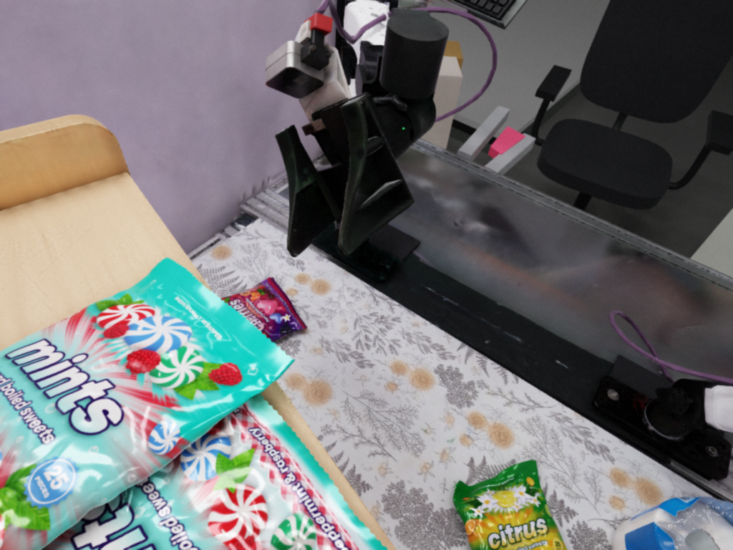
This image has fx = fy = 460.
lens-to-teal candy bag at <126, 394> distance ... 0.221 m
depth order the spot at <413, 296> vs the spot at <5, 448> - farther ... The spot at <413, 296>
more distant of the spot at <464, 213> / the spot at <161, 429> ... The spot at <464, 213>
